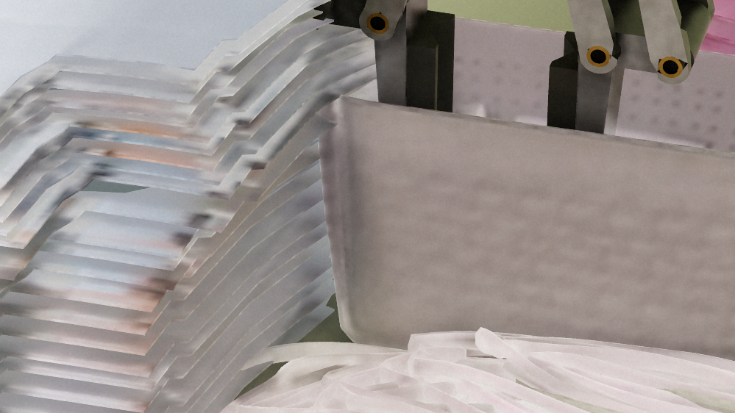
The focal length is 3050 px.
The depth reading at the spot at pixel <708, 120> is 88.0cm.
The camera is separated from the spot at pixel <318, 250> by 79.5cm.
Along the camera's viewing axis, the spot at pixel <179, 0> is 71.0cm out.
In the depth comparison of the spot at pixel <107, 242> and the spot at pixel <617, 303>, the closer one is the spot at pixel <107, 242>.
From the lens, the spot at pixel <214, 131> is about 66.7cm away.
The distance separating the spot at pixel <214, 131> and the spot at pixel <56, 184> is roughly 3.6cm.
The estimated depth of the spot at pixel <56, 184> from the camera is 66.0cm.
